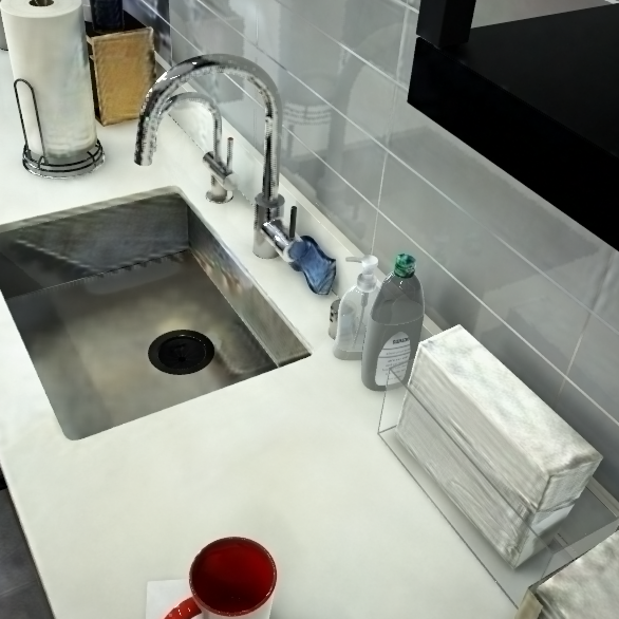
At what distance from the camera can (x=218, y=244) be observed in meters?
1.553

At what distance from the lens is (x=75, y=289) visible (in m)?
1.593

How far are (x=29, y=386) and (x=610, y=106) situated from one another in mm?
933

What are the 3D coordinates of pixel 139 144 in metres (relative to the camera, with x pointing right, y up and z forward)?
(-0.256, 0.250, 1.191)

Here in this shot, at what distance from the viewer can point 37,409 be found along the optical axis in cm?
111.5

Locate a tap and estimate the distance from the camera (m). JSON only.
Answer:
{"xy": [272, 186], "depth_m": 1.335}

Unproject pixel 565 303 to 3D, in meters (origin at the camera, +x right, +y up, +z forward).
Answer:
(0.295, 0.007, 0.904)

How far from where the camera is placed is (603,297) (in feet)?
2.791

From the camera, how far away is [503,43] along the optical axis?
518mm

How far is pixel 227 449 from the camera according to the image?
1081 millimetres

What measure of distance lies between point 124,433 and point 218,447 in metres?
0.132

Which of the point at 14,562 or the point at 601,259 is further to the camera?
the point at 14,562

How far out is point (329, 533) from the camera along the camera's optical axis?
3.242 ft

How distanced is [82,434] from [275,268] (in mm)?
431

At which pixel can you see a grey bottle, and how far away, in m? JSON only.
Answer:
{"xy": [405, 311], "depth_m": 1.087}

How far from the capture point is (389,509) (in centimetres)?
102.2

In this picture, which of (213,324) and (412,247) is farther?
(213,324)

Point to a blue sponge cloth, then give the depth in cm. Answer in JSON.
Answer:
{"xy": [324, 270], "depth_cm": 133.1}

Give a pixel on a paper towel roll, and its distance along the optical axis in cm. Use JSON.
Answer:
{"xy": [62, 99], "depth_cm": 149.1}

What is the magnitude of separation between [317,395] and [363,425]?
8.6 cm

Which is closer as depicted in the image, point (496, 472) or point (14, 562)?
point (496, 472)
